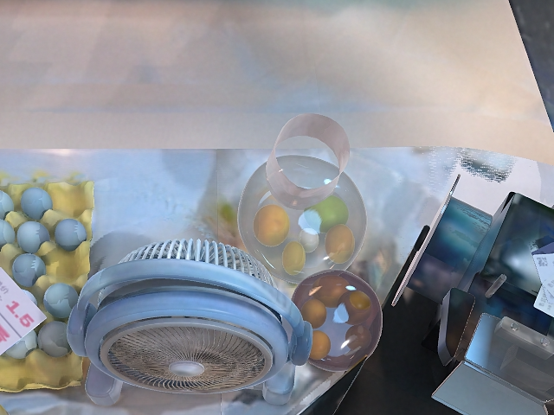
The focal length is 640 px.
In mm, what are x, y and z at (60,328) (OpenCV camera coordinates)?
(-262, 147, 767)

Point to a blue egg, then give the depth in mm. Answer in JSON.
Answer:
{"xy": [39, 201], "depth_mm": 862}

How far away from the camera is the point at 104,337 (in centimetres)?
68.9

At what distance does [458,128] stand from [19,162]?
59.20 inches

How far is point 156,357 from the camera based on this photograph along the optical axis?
66.7cm

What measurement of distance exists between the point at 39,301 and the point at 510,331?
60.4 cm

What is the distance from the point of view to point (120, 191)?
943 mm

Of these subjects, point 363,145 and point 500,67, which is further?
point 500,67

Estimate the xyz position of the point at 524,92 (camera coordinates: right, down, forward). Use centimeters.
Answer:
(84.8, -39.4, 218.0)

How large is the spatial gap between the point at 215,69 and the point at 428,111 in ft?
2.378

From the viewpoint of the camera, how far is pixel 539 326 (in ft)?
1.589

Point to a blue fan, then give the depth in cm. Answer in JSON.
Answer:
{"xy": [250, 326], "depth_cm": 63.2}

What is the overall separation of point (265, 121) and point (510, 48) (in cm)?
95.7

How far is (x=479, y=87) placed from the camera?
7.152 feet

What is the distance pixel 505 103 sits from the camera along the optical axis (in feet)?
7.056

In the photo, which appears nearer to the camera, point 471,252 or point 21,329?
point 471,252

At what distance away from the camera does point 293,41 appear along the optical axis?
223.9 centimetres

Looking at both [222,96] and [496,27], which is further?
[496,27]

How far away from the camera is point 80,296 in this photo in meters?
0.653
